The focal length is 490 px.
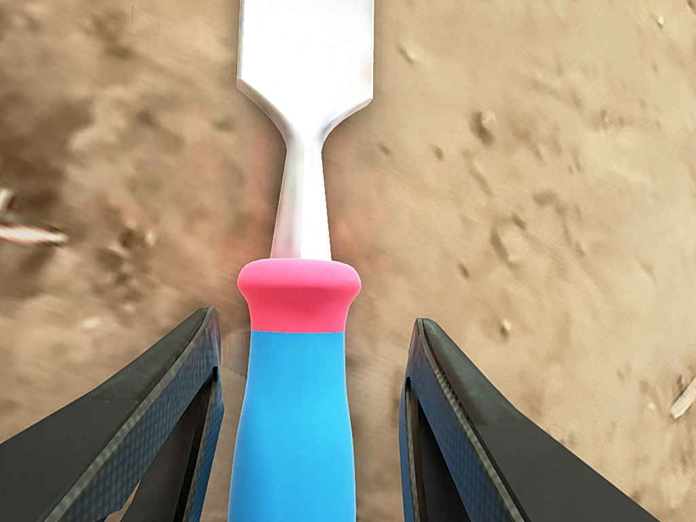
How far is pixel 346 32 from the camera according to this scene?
125 mm

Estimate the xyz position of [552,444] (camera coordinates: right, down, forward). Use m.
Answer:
(0.026, 0.023, 0.061)

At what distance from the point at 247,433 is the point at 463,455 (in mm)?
60

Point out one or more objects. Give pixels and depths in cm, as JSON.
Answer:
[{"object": "chisel", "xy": [283, 394], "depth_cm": 10.7}]

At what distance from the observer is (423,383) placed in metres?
0.085

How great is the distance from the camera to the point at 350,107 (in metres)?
0.124

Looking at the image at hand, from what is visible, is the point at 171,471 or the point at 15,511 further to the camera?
the point at 171,471

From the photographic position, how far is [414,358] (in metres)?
0.093

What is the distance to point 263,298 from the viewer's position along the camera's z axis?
0.109 meters

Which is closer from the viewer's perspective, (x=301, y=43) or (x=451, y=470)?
(x=451, y=470)

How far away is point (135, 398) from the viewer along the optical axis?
65 millimetres

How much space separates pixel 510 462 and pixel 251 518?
68 millimetres

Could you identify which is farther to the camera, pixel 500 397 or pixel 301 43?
pixel 301 43

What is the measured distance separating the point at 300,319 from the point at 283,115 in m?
0.049

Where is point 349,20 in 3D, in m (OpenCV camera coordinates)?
(0.000, -0.062, 0.126)

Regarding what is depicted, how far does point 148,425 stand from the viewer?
64 mm

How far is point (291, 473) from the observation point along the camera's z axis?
0.338ft

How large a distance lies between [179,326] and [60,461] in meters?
0.039
